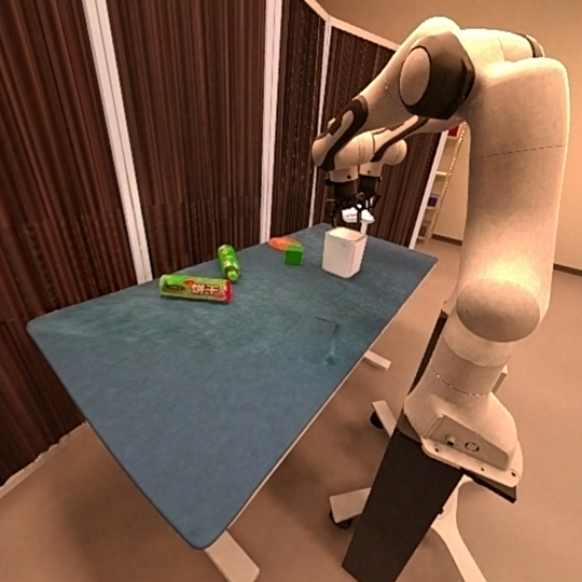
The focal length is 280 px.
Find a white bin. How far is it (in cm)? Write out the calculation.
Pixel: (343, 261)
Opposite edges: (341, 278), (345, 241)
Size in the image = sqrt((345 - 341)^2 + (278 - 241)^2) = 37 px
True size: about 15.5 cm
Distance = focal length * true size / size in the image = 280 * 15.5 / 37 = 117.3 cm
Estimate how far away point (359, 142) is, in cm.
75.0
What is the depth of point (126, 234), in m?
1.047
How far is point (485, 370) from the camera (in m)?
0.456
